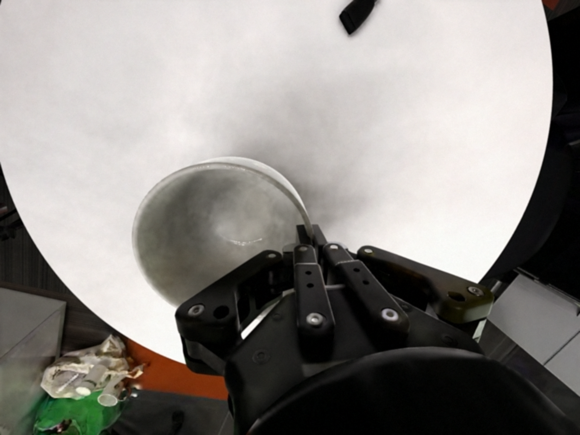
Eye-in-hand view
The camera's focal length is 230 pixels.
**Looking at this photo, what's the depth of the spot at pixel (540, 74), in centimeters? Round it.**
24 cm

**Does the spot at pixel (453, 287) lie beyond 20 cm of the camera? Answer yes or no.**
no

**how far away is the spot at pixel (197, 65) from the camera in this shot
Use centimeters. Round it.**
21 cm

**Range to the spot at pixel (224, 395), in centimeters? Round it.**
145 cm

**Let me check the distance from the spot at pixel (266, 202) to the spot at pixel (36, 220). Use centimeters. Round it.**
25 cm

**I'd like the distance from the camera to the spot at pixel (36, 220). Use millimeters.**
245 mm

